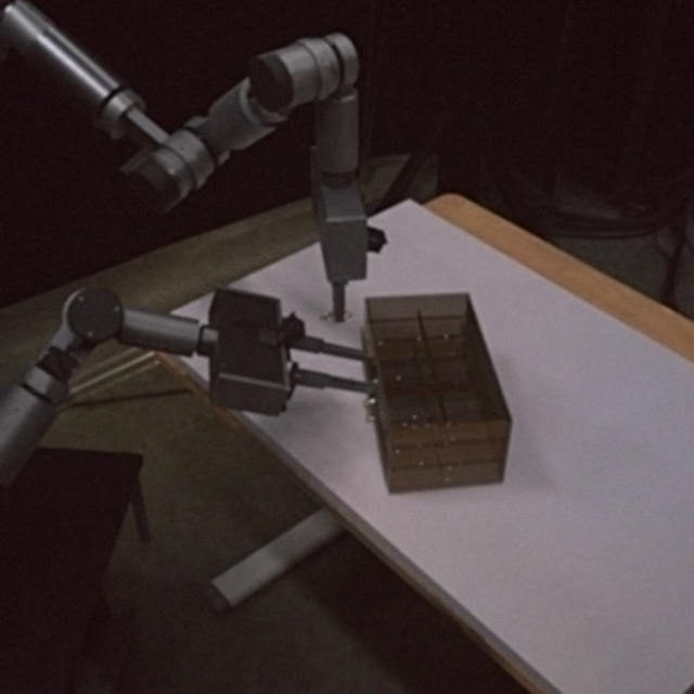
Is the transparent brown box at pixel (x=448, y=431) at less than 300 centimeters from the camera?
Yes
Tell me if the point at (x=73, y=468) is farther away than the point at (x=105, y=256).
No
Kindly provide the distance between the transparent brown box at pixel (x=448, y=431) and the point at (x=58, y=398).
Approx. 40.6 centimeters
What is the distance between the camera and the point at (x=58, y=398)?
Approx. 100.5 centimeters
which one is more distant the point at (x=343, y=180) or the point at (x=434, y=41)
The point at (x=434, y=41)
